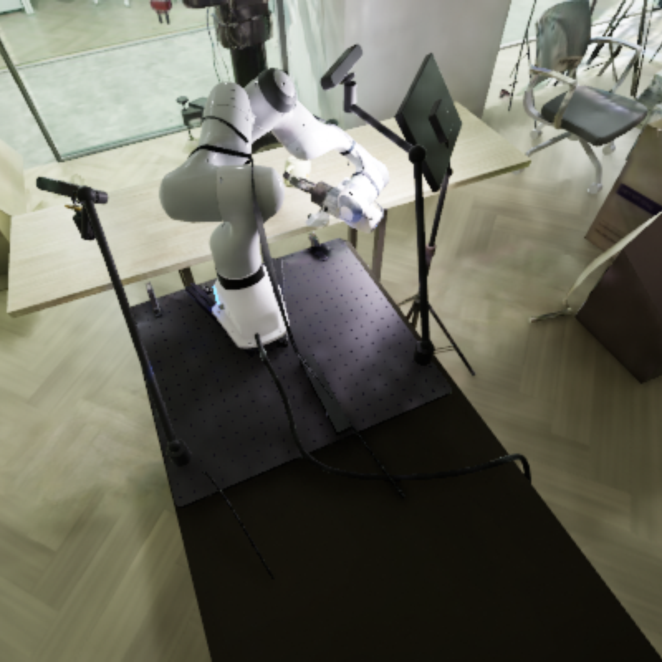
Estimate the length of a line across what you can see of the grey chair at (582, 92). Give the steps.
Physical size ≈ 64.9 cm
Endpoints: (534, 64), (637, 124)
Apparent size = √((637 - 534)² + (124 - 64)²) = 119 px
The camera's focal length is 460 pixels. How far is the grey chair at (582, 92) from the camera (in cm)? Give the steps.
Depth = focal length · physical size / apparent size = 460 · 64.9 / 119 = 250.9 cm
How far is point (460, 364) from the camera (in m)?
2.04
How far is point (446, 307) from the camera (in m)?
2.25
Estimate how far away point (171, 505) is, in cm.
174.7
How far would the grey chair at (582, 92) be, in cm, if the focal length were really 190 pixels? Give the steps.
Depth = focal length · physical size / apparent size = 190 · 64.9 / 119 = 103.6 cm
